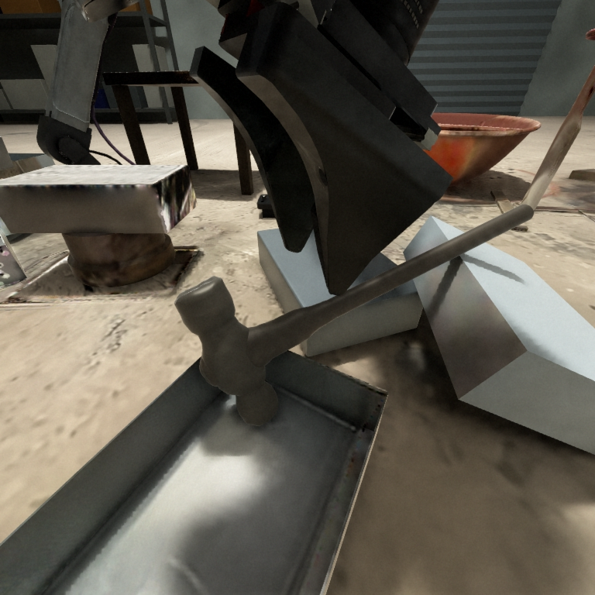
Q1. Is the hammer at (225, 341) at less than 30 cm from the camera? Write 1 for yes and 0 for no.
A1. 1

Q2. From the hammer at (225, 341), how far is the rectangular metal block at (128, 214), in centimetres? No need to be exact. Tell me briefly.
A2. approx 25 cm

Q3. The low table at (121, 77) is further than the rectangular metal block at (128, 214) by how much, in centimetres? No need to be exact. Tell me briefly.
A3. About 26 cm further away.

